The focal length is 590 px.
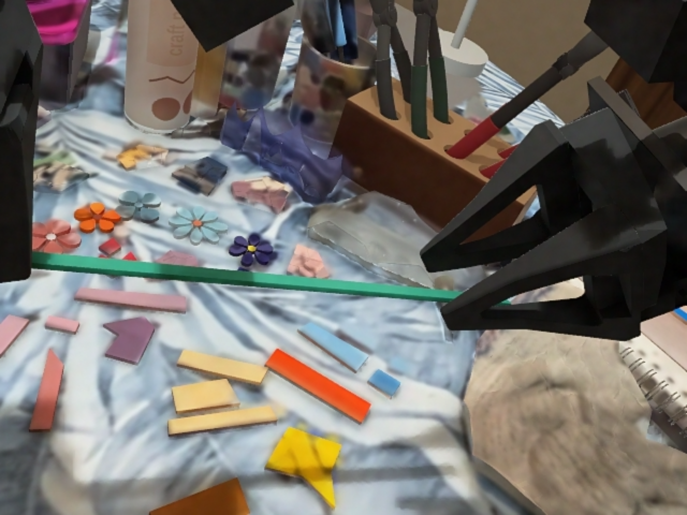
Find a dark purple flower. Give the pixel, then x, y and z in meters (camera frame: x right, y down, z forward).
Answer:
(263, 256), at (-0.061, 0.000, 0.449)

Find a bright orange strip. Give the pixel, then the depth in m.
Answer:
(350,409), 0.374 m

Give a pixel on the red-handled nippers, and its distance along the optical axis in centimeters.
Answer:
(517, 102), 46.3 centimeters

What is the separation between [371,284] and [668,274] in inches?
4.72

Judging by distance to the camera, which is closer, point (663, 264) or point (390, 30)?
point (663, 264)

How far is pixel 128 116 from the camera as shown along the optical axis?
523 millimetres

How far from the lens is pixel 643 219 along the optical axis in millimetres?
207

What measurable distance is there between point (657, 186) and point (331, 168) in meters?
0.303

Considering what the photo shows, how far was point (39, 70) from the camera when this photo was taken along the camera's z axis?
177 millimetres

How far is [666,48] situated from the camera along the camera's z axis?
0.167m

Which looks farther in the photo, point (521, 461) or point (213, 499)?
point (521, 461)

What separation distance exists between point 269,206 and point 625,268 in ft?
1.069

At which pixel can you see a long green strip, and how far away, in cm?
(155, 273), 21.7 cm

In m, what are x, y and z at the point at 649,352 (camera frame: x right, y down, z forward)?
(0.230, 0.071, 0.444)

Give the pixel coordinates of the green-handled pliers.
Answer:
(426, 28)

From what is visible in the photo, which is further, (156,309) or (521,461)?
(156,309)

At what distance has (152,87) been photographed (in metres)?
0.494

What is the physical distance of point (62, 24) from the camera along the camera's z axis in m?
0.466

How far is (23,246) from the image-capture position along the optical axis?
187mm

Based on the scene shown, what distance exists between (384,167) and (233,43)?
18.2 centimetres

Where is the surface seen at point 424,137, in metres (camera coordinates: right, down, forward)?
(0.071, -0.104, 0.514)

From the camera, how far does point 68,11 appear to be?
19.01 inches

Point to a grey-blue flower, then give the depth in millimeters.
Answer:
(146, 218), 443 millimeters
